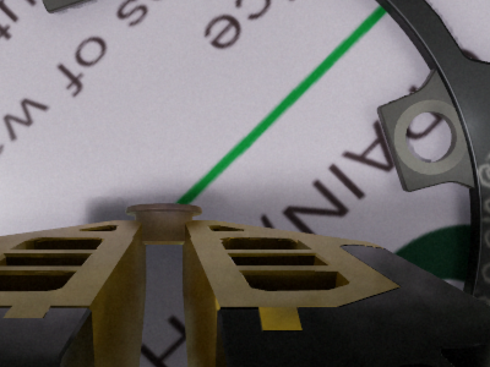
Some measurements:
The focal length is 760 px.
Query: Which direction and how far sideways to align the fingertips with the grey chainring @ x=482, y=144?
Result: 5.6 centimetres right
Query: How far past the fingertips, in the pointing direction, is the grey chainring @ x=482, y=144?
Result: 0.8 centimetres
